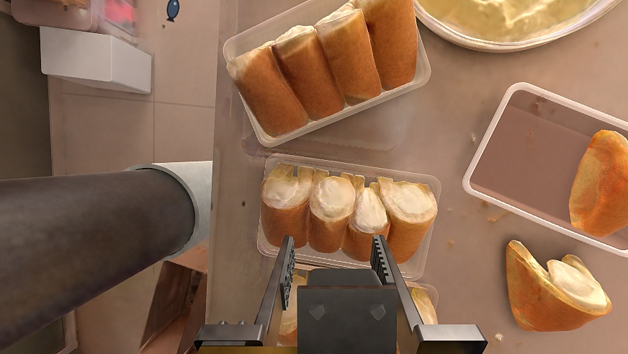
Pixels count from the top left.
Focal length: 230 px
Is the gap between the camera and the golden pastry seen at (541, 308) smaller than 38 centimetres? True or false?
True.
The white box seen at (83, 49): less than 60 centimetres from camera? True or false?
False.
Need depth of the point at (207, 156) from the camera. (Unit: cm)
Roughly 128.9 centimetres from the viewpoint.
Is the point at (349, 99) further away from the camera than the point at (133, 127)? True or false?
False.
